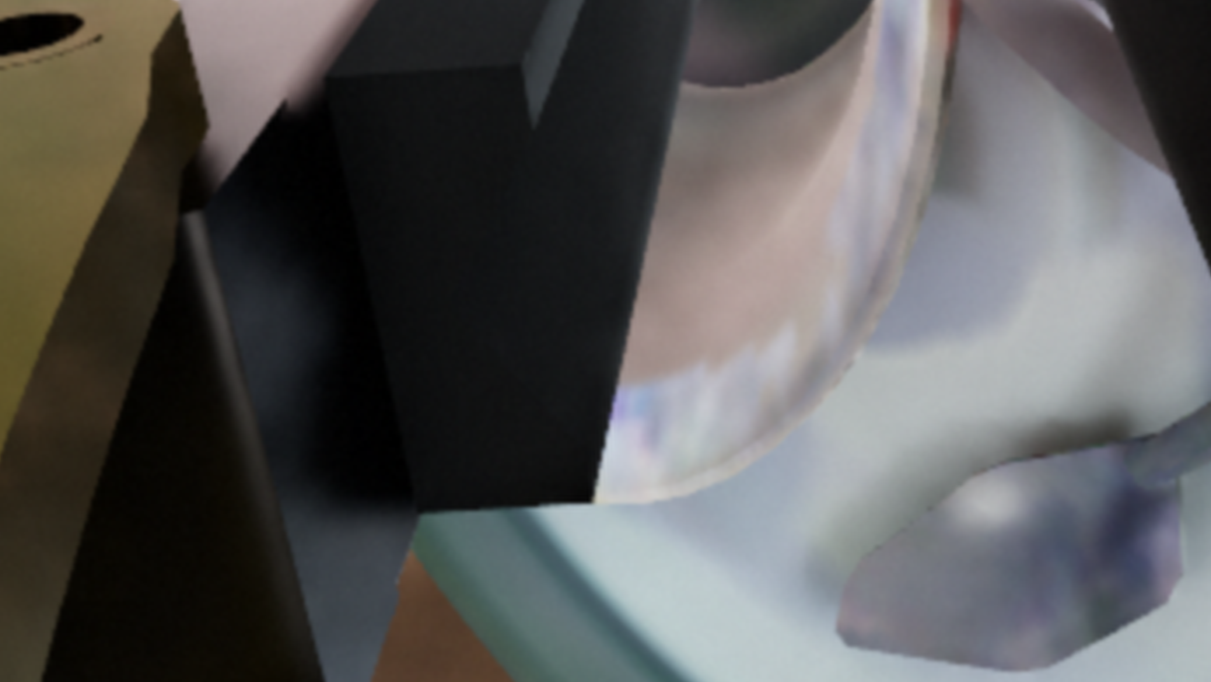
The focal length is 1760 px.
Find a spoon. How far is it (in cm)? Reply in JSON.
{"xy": [999, 540], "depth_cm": 21.7}
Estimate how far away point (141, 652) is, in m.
0.060
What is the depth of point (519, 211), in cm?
8.1
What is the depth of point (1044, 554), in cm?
21.3
